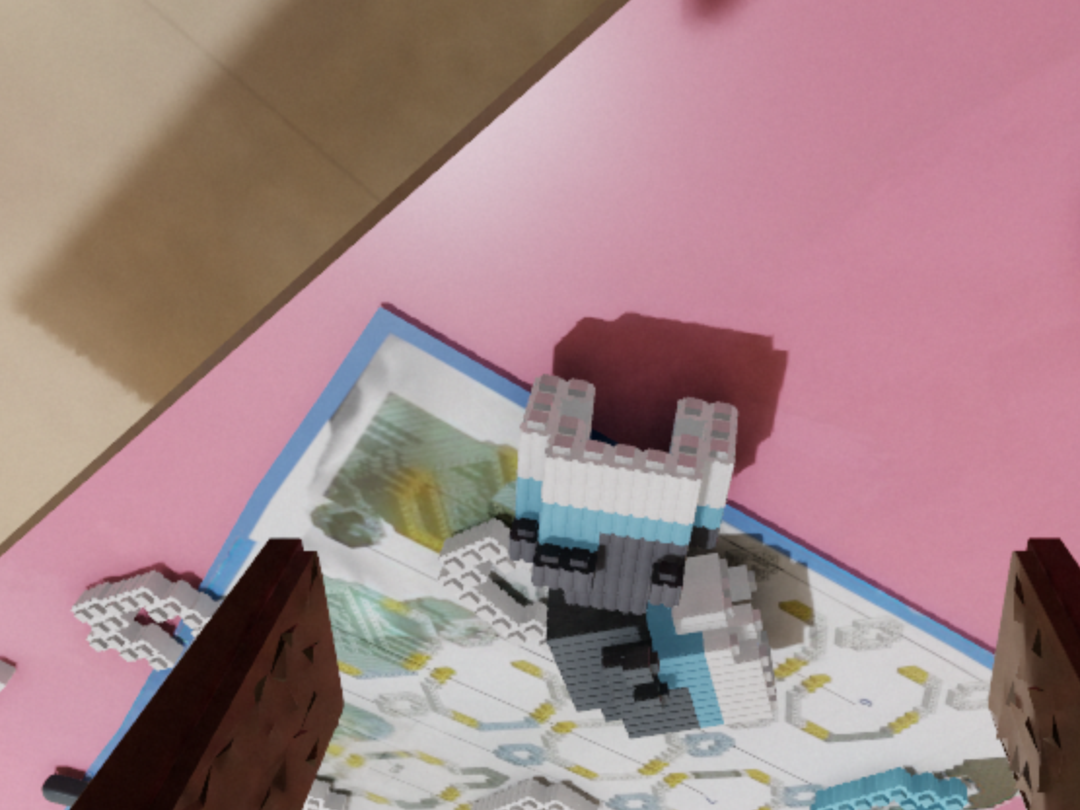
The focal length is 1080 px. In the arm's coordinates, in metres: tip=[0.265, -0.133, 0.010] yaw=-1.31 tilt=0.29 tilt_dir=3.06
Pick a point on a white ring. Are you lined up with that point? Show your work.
White ring: pixel (479, 592)
Where the gripper would land: (723, 212)
Gap right in the picture ≈ -0.055 m
Gap up in the picture ≈ -0.103 m
Picture right, in the arm's axes = (cos(yaw), sin(yaw)) = (cos(-1.31), sin(-1.31)) = (0.258, -0.966)
Picture up, in the arm's axes = (-sin(yaw), cos(yaw)) = (0.966, 0.258)
Move = gap right * picture right + gap up * picture up = -0.055 * (0.258, -0.966) + (-0.103) * (0.966, 0.258) = (-0.114, 0.027) m
New position = tip + move = (0.265, -0.133) + (-0.114, 0.027) = (0.151, -0.106) m
Length of the move = sqrt((-0.114)^2 + 0.027^2) = 0.117 m
Lined up (within 0.02 m)? 0.117 >= 0.02, so no
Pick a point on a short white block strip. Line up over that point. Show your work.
Short white block strip: pixel (2, 670)
Where the gripper would land: (723, 212)
Gap right in the picture ≈ -0.204 m
Gap up in the picture ≈ -0.165 m
Picture right, in the arm's axes = (cos(yaw), sin(yaw)) = (cos(-1.31), sin(-1.31)) = (0.258, -0.966)
Picture up, in the arm's axes = (-sin(yaw), cos(yaw)) = (0.966, 0.258)
Move = gap right * picture right + gap up * picture up = -0.204 * (0.258, -0.966) + (-0.165) * (0.966, 0.258) = (-0.212, 0.154) m
New position = tip + move = (0.265, -0.133) + (-0.212, 0.154) = (0.053, 0.021) m
Length of the move = sqrt((-0.212)^2 + 0.154^2) = 0.262 m
Lined up before moving (within 0.02 m)? 0.262 >= 0.02, so no
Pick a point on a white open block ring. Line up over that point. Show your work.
White open block ring: pixel (141, 641)
Where the gripper would land: (723, 212)
Gap right in the picture ≈ -0.150 m
Gap up in the picture ≈ -0.137 m
Picture right, in the arm's axes = (cos(yaw), sin(yaw)) = (cos(-1.31), sin(-1.31)) = (0.258, -0.966)
Picture up, in the arm's axes = (-sin(yaw), cos(yaw)) = (0.966, 0.258)
Move = gap right * picture right + gap up * picture up = -0.150 * (0.258, -0.966) + (-0.137) * (0.966, 0.258) = (-0.171, 0.110) m
New position = tip + move = (0.265, -0.133) + (-0.171, 0.110) = (0.094, -0.023) m
Length of the move = sqrt((-0.171)^2 + 0.110^2) = 0.203 m
Lined up before moving (within 0.02 m)? 0.203 >= 0.02, so no
